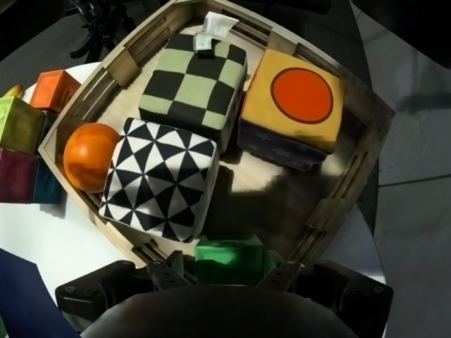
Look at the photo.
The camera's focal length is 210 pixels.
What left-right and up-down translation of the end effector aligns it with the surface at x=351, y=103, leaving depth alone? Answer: Right: 0.151 m, up: 0.157 m
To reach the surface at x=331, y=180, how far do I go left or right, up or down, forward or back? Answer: Right: 0.118 m, up: 0.068 m, forward: 0.045 m
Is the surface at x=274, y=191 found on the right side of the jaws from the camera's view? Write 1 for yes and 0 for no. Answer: 1
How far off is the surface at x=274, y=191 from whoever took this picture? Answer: About 0.214 m
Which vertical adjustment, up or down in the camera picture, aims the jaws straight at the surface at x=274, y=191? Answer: Up
